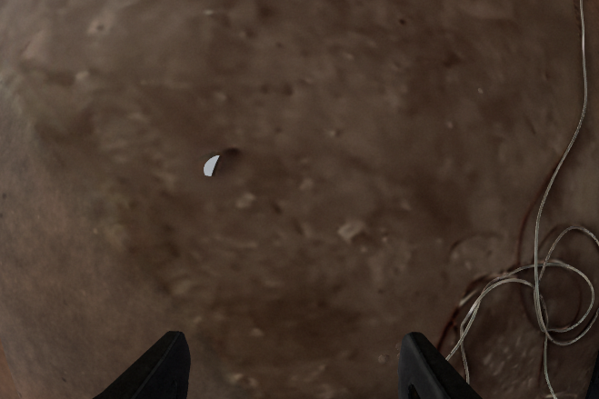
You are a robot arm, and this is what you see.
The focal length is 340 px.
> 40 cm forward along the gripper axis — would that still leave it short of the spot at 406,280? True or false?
false
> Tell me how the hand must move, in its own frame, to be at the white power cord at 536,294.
right 31.7 cm, then down 18.9 cm, then forward 19.8 cm
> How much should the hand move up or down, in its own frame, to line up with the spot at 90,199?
down 10.0 cm
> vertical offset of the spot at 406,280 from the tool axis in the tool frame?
down 18.1 cm
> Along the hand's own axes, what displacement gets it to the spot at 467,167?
right 20.7 cm, then down 6.0 cm, then forward 29.2 cm
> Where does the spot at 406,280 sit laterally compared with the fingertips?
right 13.2 cm
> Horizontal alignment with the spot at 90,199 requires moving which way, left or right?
left
